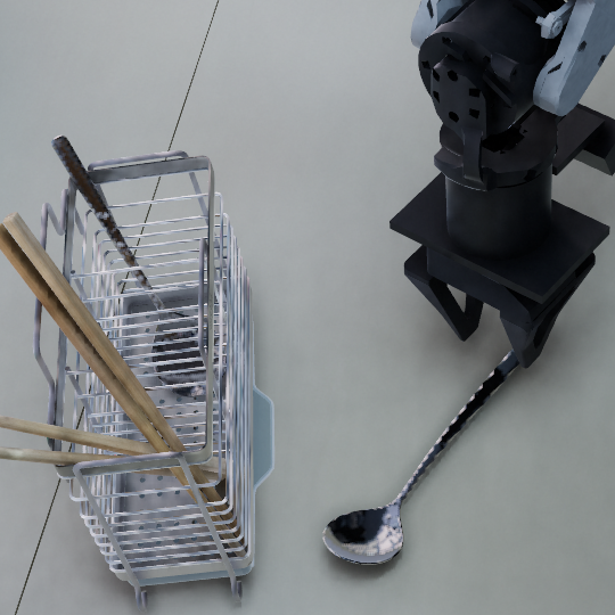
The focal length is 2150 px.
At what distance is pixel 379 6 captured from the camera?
4.795ft

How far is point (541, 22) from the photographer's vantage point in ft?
3.473

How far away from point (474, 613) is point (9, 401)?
329mm

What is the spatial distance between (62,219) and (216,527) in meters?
0.192

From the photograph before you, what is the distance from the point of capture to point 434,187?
1.208 m

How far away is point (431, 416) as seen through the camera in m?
1.260

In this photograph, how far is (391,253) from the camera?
1.336 metres

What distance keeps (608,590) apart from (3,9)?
635 mm

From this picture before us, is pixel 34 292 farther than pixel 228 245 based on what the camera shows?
No

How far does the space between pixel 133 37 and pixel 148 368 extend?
11.77 inches

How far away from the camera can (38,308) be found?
1.123 metres

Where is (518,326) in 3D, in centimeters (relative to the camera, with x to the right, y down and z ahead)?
(11.5, 1.0, 117.4)

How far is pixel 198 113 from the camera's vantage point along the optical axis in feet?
4.706

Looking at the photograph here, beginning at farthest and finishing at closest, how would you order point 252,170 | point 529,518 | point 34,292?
point 252,170 > point 529,518 > point 34,292

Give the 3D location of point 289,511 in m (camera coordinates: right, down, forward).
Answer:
(-0.010, 0.118, 1.239)

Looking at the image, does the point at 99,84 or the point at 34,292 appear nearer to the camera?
the point at 34,292

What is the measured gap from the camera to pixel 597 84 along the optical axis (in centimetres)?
138.5
